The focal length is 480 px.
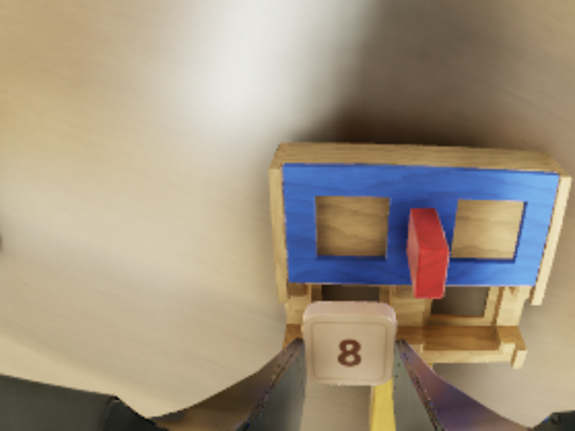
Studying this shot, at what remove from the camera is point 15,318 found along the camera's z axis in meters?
0.214

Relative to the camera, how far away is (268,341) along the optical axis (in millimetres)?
196

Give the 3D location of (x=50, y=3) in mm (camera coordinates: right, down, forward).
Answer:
(-84, -73, 144)

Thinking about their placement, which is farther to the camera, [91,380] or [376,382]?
[91,380]

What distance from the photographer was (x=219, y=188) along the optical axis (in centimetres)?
16.7

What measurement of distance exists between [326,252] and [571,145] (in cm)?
9.1

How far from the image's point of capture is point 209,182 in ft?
0.547

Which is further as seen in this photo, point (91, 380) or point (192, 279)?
point (91, 380)

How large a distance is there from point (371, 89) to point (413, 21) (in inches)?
0.98

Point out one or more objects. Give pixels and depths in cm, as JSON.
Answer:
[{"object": "wooden box", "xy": [483, 207], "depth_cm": 13.7}, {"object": "beige block", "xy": [351, 335], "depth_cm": 13.8}]

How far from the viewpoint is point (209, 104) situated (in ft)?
0.505

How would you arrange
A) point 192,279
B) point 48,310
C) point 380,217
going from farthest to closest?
1. point 48,310
2. point 192,279
3. point 380,217

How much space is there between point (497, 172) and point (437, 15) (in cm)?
5.1

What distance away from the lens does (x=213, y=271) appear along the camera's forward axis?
7.23 inches

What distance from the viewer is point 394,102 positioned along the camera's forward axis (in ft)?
0.478

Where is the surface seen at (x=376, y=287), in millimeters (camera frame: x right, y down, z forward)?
(33, 27, 178)

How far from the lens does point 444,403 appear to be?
8.4cm

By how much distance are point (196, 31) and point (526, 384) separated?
0.200 meters
